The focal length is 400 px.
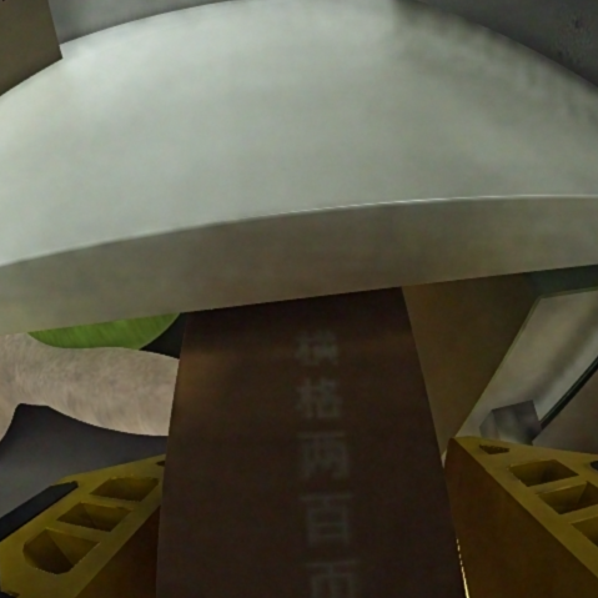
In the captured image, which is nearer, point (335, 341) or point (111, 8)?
point (335, 341)

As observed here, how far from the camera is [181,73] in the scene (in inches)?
3.54

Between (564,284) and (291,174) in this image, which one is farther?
(564,284)

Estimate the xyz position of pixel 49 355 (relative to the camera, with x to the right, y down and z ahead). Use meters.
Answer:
(-0.157, 0.034, 0.217)

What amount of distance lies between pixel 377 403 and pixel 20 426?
0.981 feet

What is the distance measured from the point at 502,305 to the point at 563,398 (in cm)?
6.3

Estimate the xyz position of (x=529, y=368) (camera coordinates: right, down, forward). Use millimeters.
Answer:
(61, 19, 93)

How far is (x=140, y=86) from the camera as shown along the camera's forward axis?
0.284 feet

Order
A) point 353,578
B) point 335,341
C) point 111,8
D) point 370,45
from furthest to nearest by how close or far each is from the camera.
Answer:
1. point 111,8
2. point 370,45
3. point 335,341
4. point 353,578

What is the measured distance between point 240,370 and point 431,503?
0.119 ft

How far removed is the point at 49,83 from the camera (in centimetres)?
12.1

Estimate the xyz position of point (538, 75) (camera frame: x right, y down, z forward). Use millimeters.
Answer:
(60, -59, 79)

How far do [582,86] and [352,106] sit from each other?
0.070 m

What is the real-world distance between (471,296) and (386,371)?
0.050m

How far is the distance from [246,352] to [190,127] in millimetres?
39

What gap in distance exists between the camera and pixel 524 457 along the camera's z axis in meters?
0.066

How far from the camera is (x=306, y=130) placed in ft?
0.186

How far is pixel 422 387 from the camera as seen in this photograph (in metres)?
0.062

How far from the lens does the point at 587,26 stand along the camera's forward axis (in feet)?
0.243

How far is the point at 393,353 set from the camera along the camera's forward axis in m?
0.066

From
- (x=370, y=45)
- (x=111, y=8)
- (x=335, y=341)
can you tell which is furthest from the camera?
(x=111, y=8)

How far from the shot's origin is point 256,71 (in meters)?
0.082

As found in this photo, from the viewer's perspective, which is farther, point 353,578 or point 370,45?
point 370,45
